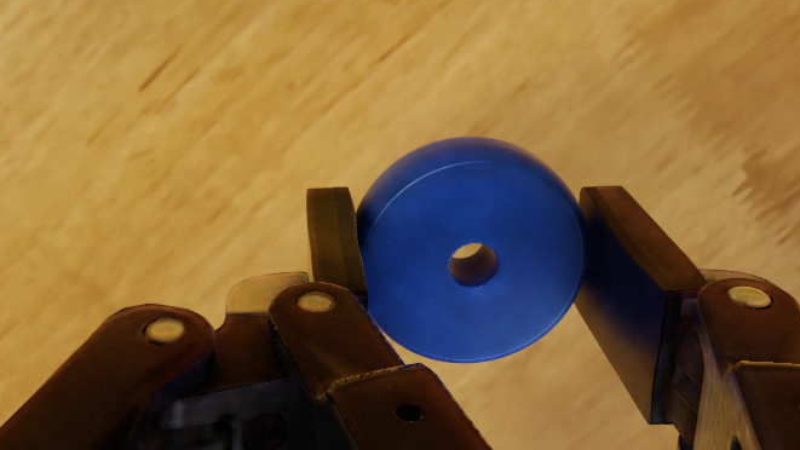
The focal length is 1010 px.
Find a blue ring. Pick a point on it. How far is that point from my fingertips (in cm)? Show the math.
Where the fingertips would meet: at (459, 238), depth ~ 17.3 cm
Blue ring: at (488, 293), depth ~ 16.3 cm
Forward = object depth - fingertip depth = 16.3 - 17.3 = -1.0 cm
Right of the fingertips ~ 0.3 cm
Down from the fingertips ~ 0.8 cm
Straight-line distance = sqrt(forward**2 + right**2 + down**2) = sqrt((-1.0)**2 + 0.3**2 + 0.8**2) = 1.3 cm
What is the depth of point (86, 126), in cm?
23.6
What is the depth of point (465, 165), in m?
0.156
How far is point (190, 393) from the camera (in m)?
0.116
